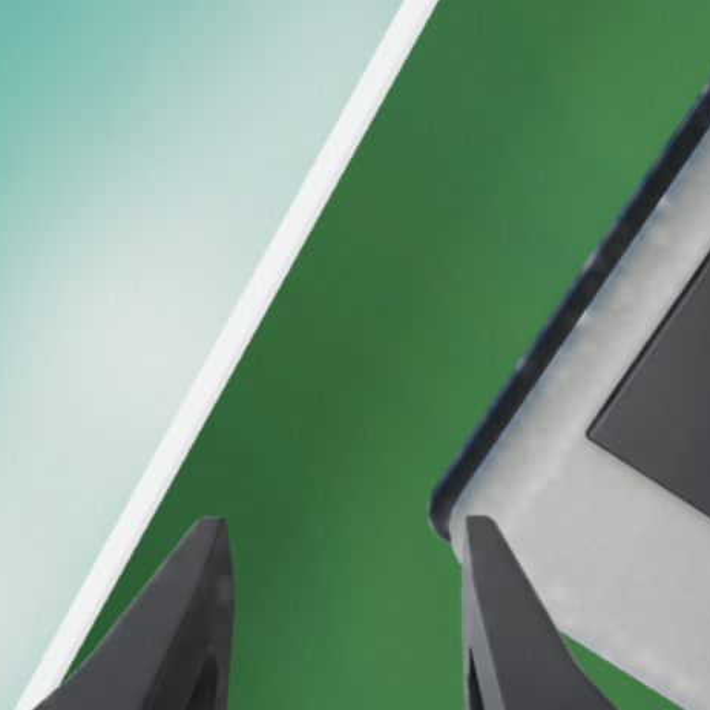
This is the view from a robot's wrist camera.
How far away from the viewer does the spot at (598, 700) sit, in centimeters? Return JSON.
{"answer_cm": 10}

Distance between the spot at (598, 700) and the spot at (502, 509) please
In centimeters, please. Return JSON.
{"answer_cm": 75}

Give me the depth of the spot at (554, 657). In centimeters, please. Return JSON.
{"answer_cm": 10}

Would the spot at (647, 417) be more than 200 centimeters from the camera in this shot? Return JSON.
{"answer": false}

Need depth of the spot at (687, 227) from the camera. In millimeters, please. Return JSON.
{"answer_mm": 800}

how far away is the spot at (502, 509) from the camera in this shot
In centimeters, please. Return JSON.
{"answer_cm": 84}

